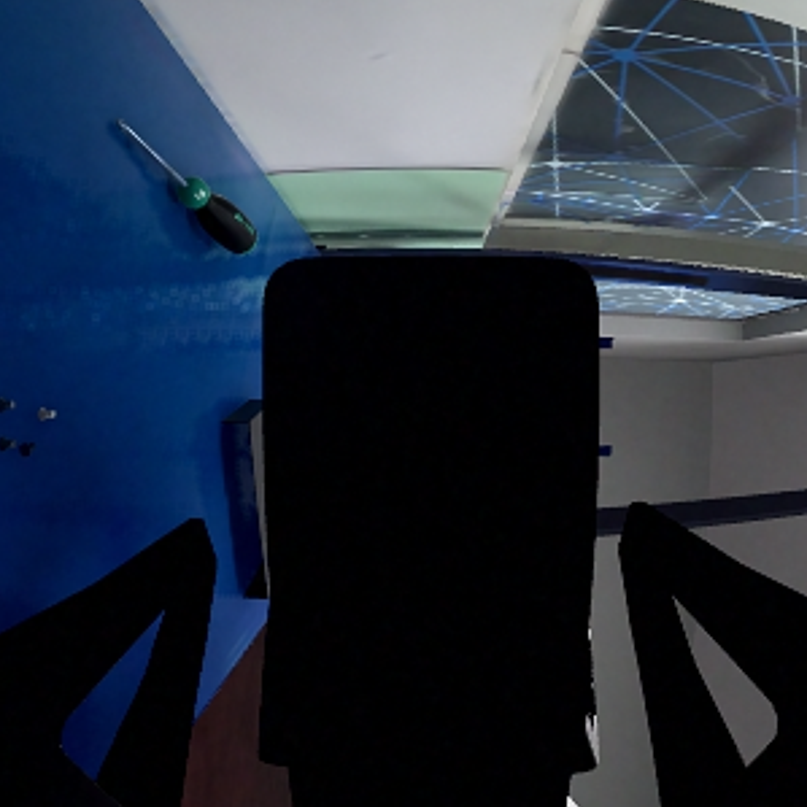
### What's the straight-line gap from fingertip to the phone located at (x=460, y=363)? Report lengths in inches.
1.5in

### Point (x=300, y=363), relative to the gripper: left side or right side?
left

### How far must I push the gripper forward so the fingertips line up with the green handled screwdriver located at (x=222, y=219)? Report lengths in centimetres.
24.8cm

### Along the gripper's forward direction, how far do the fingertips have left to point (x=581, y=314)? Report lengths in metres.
0.033m

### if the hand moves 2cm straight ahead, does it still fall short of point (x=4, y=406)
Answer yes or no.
yes

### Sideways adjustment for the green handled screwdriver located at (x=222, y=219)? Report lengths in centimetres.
left by 11.7cm

